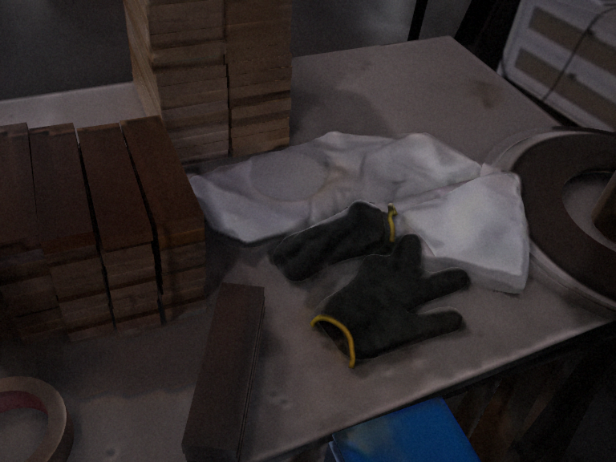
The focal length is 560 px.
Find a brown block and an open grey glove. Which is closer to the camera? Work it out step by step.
Brown block: at (216, 372), depth ~ 51.4 cm
Open grey glove: at (380, 301), depth ~ 65.8 cm
Depths: 51.4 < 65.8
Answer: brown block
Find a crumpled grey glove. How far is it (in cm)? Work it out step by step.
Position in the image: (356, 241)
Edge pixels: (319, 222), (340, 261)
Size in pixels = sqrt((340 - 319)**2 + (261 - 222)**2) = 44 px
Actual size ~ 5.8 cm
Depth = focal length * actual size / size in pixels = 560 * 5.8 / 44 = 73.8 cm
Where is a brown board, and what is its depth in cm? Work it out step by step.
Position in the image: (162, 200)
Edge pixels: (139, 182), (182, 166)
Size in pixels = sqrt((182 - 139)**2 + (182 - 166)**2) = 46 px
Actual size ~ 4.7 cm
Depth = focal length * actual size / size in pixels = 560 * 4.7 / 46 = 57.2 cm
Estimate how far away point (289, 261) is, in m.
0.682
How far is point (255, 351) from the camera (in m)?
0.553
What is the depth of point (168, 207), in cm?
54.2
